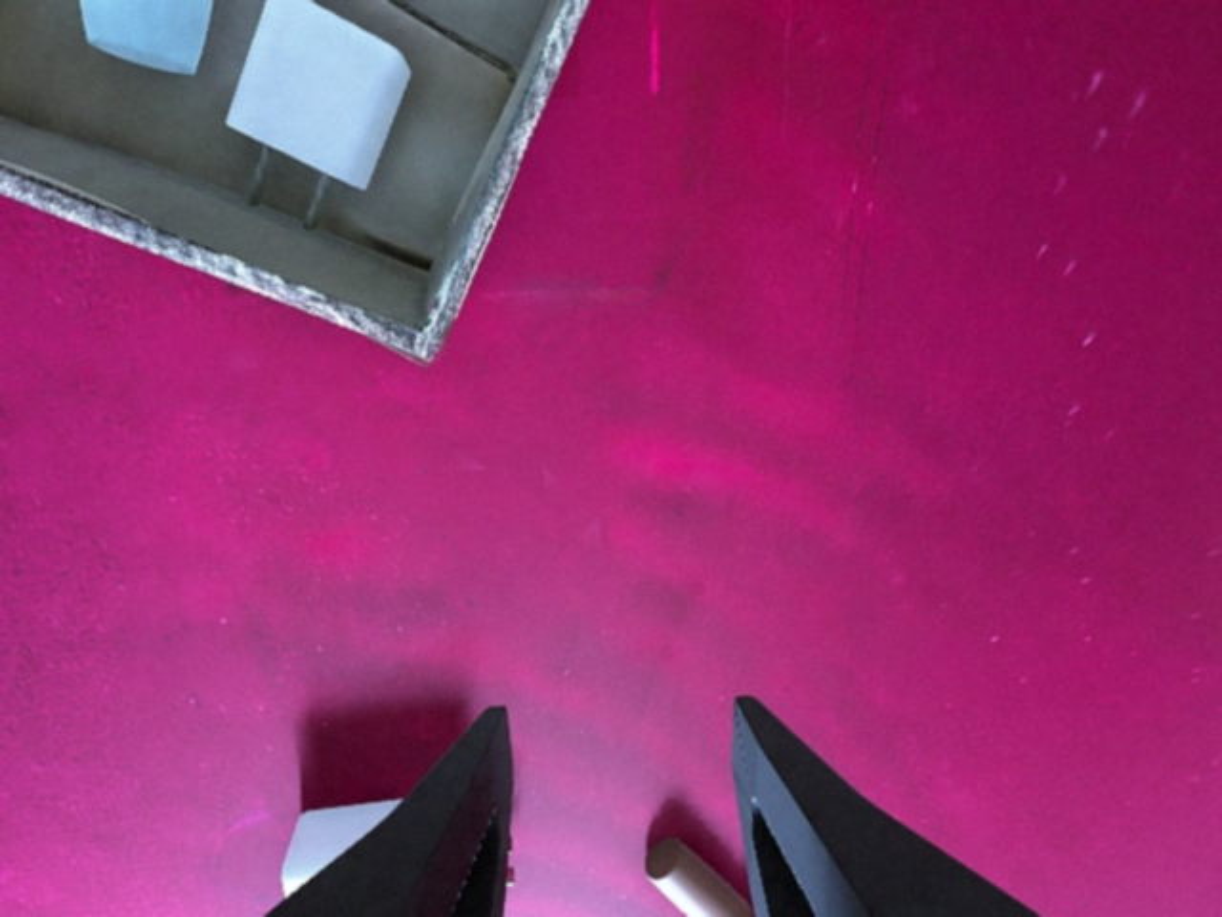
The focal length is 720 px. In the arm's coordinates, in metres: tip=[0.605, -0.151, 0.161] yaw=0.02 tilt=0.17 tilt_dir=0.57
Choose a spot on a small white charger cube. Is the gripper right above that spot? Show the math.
Small white charger cube: pixel (314, 63)
Spot straight below the gripper: (559, 502)
Error right in the image ≈ -0.046 m
Error up in the image ≈ 0.109 m
Image right, in the arm's axes = (cos(yaw), sin(yaw)) = (cos(0.02), sin(0.02)) = (1.000, 0.020)
Image up, in the arm's axes = (-sin(yaw), cos(yaw)) = (-0.020, 1.000)
Move = error right × image right + error up × image up = -0.046 × (1.000, 0.020) + 0.109 × (-0.020, 1.000) = (-0.048, 0.108) m
New position = tip + move = (0.605, -0.151) + (-0.048, 0.108) = (0.557, -0.043) m
Length of the move = √((-0.048)² + 0.108²) = 0.118 m
Lined up (within 0.02 m)? 0.118 ≥ 0.02, so no
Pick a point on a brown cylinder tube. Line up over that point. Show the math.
Brown cylinder tube: pixel (688, 889)
Spot straight below the gripper: (559, 502)
Error right in the image ≈ 0.033 m
Error up in the image ≈ -0.134 m
Image right, in the arm's axes = (cos(yaw), sin(yaw)) = (cos(0.02), sin(0.02)) = (1.000, 0.020)
Image up, in the arm's axes = (-sin(yaw), cos(yaw)) = (-0.020, 1.000)
Move = error right × image right + error up × image up = 0.033 × (1.000, 0.020) + (-0.134) × (-0.020, 1.000) = (0.036, -0.133) m
New position = tip + move = (0.605, -0.151) + (0.036, -0.133) = (0.641, -0.284) m
Length of the move = √(0.036² + (-0.133)²) = 0.138 m
Lined up already (within 0.02 m)? 0.138 ≥ 0.02, so no
